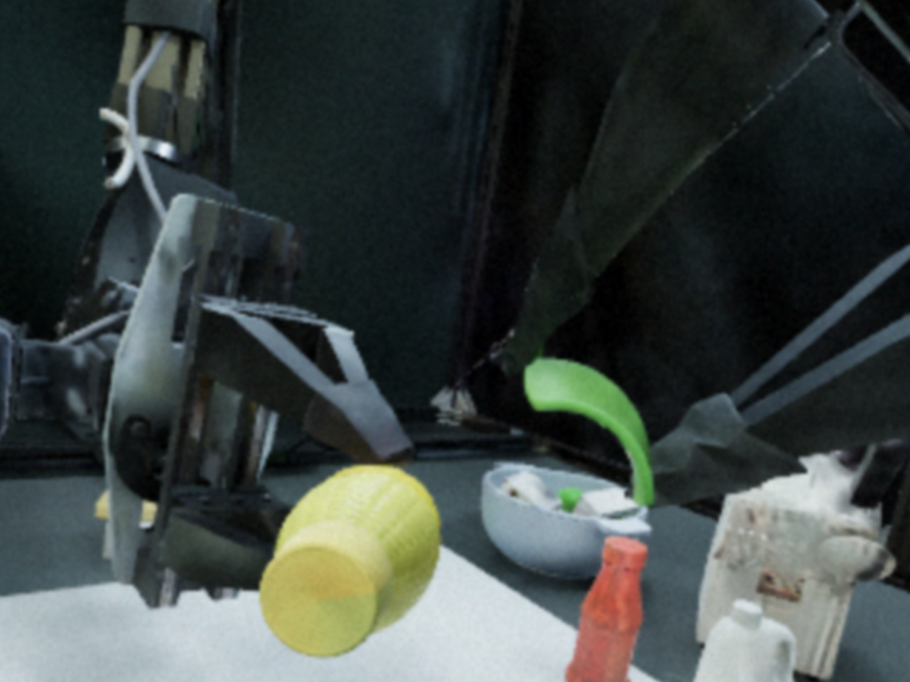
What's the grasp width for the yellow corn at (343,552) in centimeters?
Approx. 3.6 cm.
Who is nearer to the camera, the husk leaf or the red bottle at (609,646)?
The husk leaf.
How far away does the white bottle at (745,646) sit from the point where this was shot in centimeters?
Approx. 28.3 cm.
